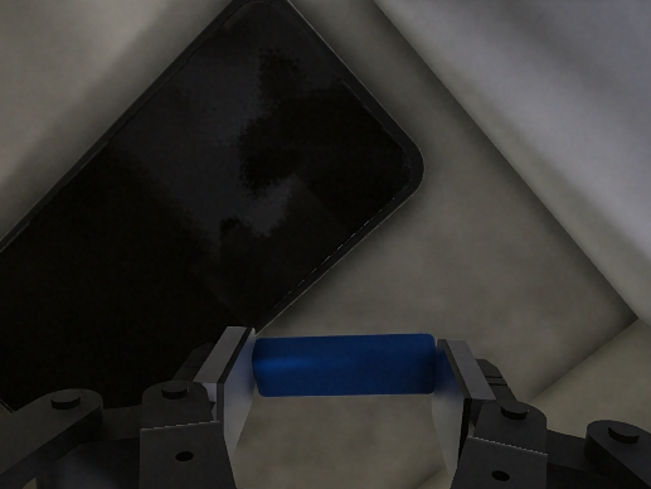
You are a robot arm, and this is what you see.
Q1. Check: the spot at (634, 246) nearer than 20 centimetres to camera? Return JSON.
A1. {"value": true}

